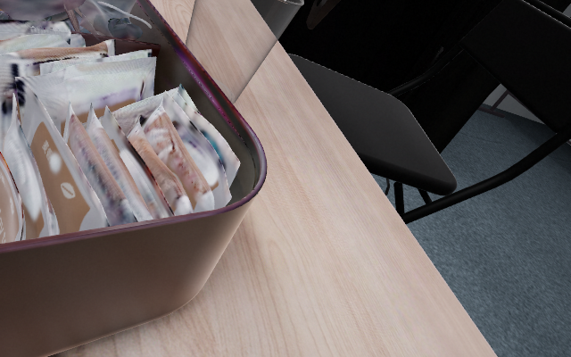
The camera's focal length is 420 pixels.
From where this photo was taken, how far away is the point at (250, 292)? Reply in plain English.
The range from the camera to the point at (250, 292) is 19.9 cm.
Does the point at (121, 244) lie beyond 30 cm of the camera?
No
Work out how far the point at (295, 92) is from the camera's viewpoint. Reply in plain English.
The point at (295, 92) has a depth from the camera of 40.4 cm.
At what distance from the camera does the point at (21, 192) appear? Reply in plain English.
The distance between the lens and the point at (21, 192) is 12.9 cm.
Please report the distance between the lens and the point at (124, 154). Reply in plain English.
The range from the camera to the point at (124, 154) is 15.6 cm.
Find the distance between the point at (21, 192) and the point at (121, 244). Reply in plain English.
The vector from the point at (21, 192) to the point at (121, 244) has a length of 4.1 cm.
Could you tell me how far apart the point at (250, 292) and the point at (295, 92) really are? Reply in plain English.
As the crow flies, the point at (250, 292) to the point at (295, 92) is 24.8 cm.
